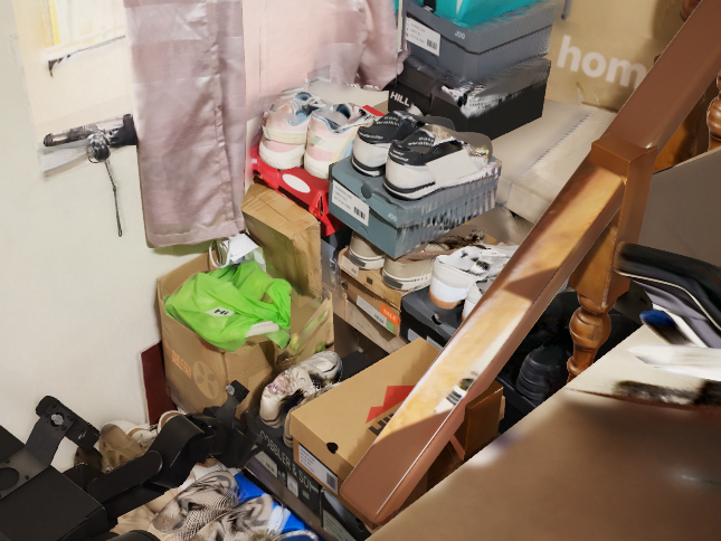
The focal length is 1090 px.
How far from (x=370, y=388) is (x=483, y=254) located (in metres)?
0.351

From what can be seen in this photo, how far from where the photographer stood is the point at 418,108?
89.50 inches

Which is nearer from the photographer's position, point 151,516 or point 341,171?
point 341,171

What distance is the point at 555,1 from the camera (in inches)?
89.91

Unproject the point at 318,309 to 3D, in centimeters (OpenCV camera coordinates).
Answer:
(-8.2, 7.5, 210.6)

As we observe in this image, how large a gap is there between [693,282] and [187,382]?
1137mm

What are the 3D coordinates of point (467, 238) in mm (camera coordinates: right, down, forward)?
(210, -62, 2129)

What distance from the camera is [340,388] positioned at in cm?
186.6

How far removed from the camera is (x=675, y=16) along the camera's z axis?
7.233ft

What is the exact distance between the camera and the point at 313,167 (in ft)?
6.931

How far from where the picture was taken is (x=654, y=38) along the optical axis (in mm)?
2244

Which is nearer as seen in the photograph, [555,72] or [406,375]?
[406,375]

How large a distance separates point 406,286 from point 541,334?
0.971 ft

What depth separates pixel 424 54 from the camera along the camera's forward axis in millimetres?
2256

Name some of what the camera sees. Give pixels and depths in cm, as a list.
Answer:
- dark shoe box [528,75]: 222.4 cm
- red box [318,200]: 210.4 cm
- grey shoe box [470,208]: 208.5 cm
- brown carton [302,254]: 206.9 cm
- tan shoe box [385,311]: 212.3 cm

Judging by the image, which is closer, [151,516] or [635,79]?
[151,516]

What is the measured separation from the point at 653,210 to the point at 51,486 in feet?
2.915

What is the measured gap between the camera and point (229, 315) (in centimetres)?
198.1
